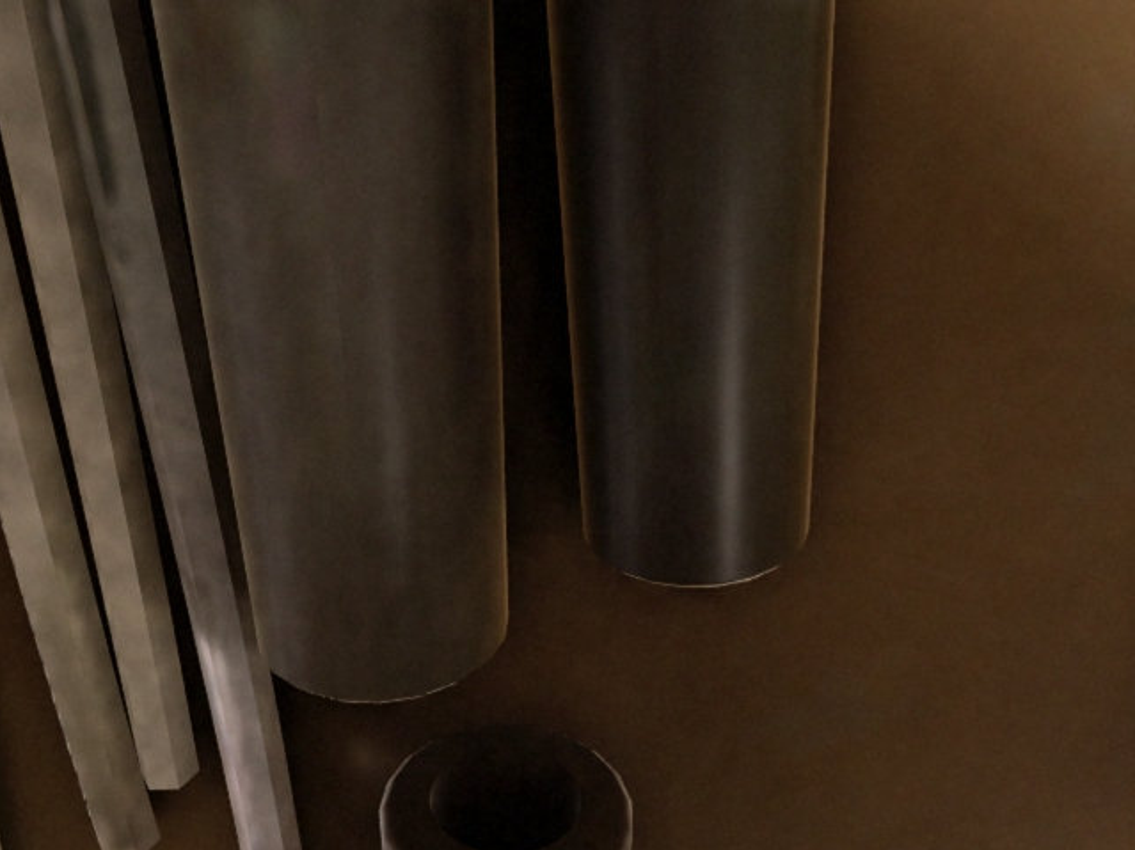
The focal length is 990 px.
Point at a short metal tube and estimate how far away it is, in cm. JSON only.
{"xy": [540, 802], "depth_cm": 8.2}
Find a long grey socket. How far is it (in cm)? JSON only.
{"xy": [320, 229], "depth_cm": 5.6}
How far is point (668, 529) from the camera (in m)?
0.070
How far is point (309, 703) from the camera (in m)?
0.096
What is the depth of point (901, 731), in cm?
9.9
